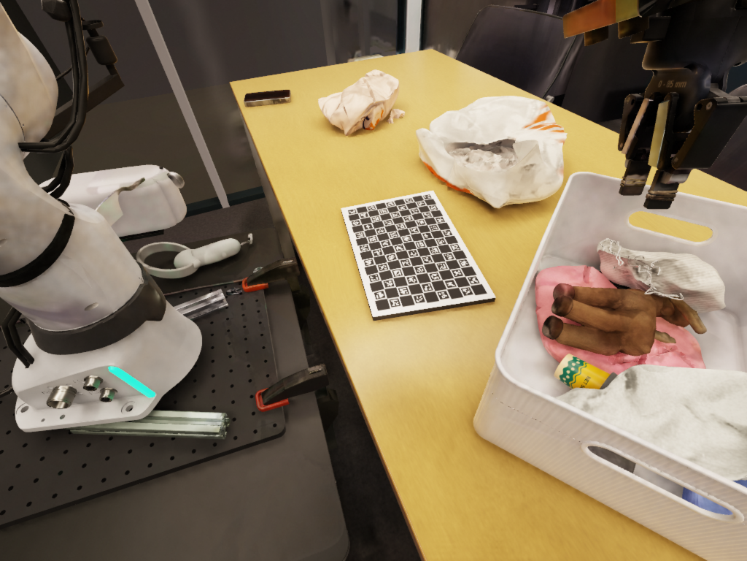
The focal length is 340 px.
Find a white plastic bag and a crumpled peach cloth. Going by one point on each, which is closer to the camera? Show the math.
White plastic bag: at (467, 153), depth ≈ 80.8 cm
Crumpled peach cloth: at (356, 114), depth ≈ 94.4 cm
Comparison: 80.8 < 94.4
Closer to the camera: white plastic bag
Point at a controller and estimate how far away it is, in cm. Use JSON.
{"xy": [191, 256], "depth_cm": 65.6}
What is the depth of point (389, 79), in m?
1.018
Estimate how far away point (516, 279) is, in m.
0.576
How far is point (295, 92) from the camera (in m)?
1.247
